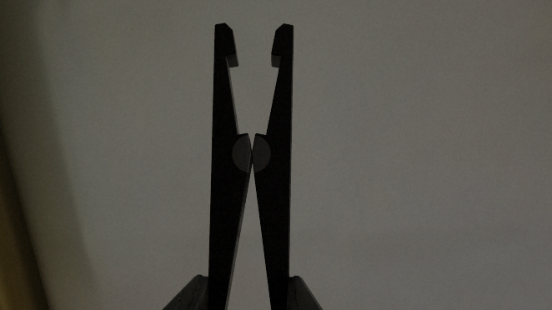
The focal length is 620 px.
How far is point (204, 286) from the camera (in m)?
0.135
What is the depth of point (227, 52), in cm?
14.7
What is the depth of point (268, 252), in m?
0.143
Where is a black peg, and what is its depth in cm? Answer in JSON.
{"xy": [235, 186], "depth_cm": 14.5}
